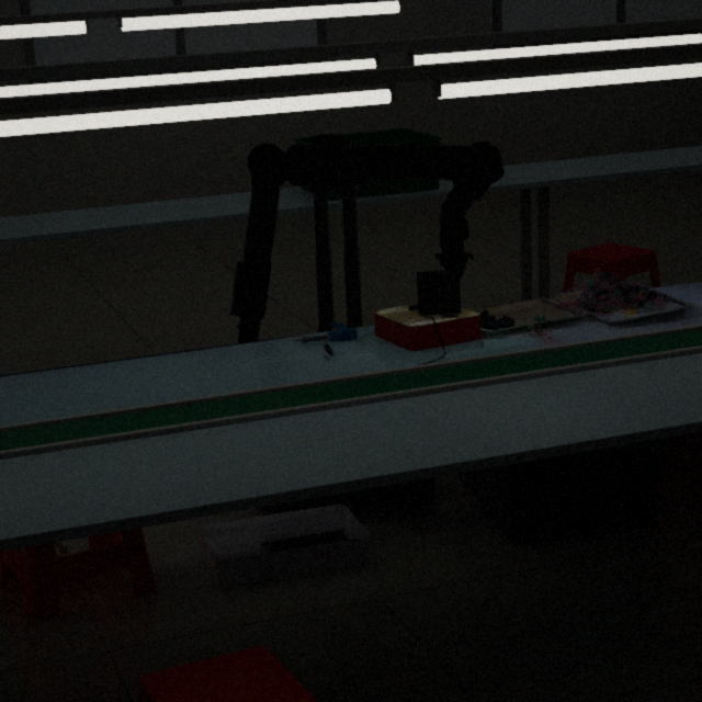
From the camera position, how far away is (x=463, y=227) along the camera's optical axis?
14.590 ft

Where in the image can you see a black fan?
(445,298)

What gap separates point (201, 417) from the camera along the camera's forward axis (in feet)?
12.36

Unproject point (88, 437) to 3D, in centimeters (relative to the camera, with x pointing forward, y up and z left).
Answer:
(365.8, -20.4, 62.1)

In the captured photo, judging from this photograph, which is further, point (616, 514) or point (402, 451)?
point (616, 514)

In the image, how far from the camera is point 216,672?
309.1 cm

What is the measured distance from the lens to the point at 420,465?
11.098ft

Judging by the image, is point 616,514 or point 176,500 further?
point 616,514

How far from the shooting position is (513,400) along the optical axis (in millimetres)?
3800

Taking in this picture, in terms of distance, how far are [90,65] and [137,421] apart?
2.930 feet

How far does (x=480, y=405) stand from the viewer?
3777 millimetres

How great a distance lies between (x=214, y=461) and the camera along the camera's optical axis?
11.377ft

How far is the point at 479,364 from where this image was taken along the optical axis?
4101 mm

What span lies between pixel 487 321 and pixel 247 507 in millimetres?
1427

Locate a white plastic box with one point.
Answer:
(223, 543)

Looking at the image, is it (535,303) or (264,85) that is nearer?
(264,85)

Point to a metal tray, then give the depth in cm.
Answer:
(624, 319), 441.3 cm

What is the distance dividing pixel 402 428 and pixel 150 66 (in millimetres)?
1121

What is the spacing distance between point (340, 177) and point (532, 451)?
1692 mm

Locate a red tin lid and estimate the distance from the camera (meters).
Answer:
(403, 317), 4.388 meters

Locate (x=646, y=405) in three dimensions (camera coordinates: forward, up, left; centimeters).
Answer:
(372.2, -13.1, -71.1)
